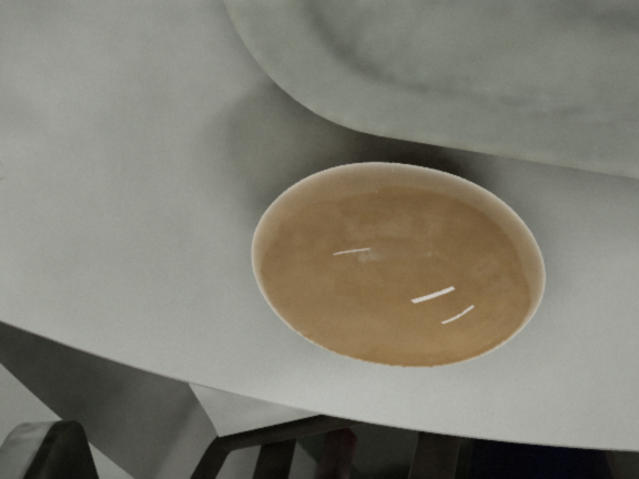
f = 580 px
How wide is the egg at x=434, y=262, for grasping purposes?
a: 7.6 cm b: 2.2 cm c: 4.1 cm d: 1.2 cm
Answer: c
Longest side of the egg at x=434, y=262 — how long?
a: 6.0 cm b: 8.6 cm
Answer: a
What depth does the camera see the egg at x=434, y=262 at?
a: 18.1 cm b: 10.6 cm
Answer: b
